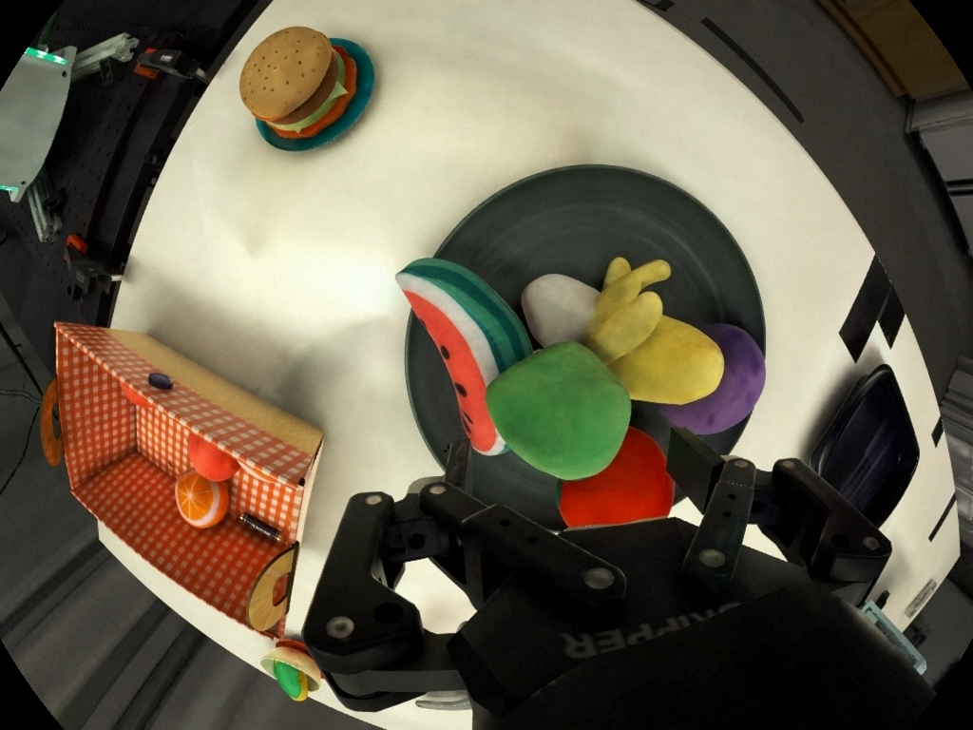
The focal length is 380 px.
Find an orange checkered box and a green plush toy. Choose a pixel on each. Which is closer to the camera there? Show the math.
Orange checkered box: at (245, 567), depth ≈ 25.8 cm
Green plush toy: at (565, 397), depth ≈ 15.9 cm
Comparison: 15.9 < 25.8
Closer to the camera: green plush toy
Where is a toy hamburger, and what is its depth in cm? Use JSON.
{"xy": [271, 94], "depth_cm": 16.6}
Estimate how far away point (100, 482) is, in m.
0.227
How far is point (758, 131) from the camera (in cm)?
21.9
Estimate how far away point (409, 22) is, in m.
0.207
